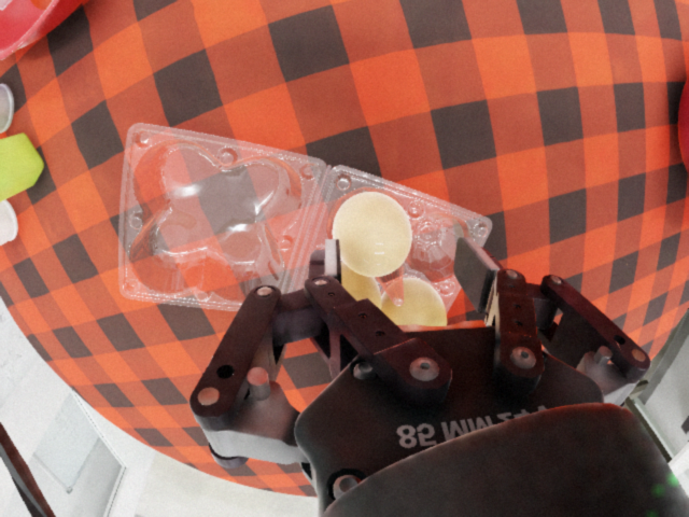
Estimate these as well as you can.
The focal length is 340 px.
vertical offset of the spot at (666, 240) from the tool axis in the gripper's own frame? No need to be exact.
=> Down 2 centimeters.
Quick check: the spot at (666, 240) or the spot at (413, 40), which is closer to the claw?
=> The spot at (413, 40).
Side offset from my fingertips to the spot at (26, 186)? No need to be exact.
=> Left 28 centimeters.
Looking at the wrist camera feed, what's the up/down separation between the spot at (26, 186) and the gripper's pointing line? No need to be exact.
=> Up 4 centimeters.
